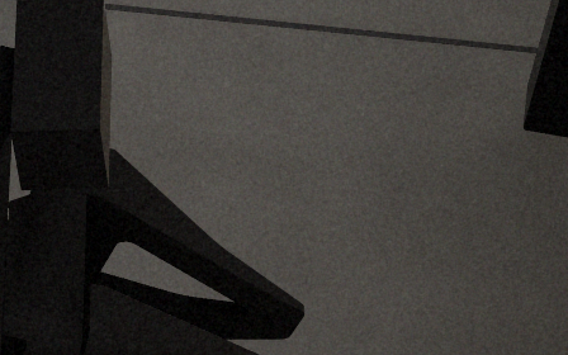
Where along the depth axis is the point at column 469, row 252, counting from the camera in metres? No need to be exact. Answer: 1.9 m
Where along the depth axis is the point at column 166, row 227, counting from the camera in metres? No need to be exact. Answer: 0.9 m
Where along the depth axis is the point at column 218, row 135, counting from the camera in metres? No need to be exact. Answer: 1.9 m
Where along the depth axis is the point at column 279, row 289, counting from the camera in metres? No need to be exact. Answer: 1.0 m
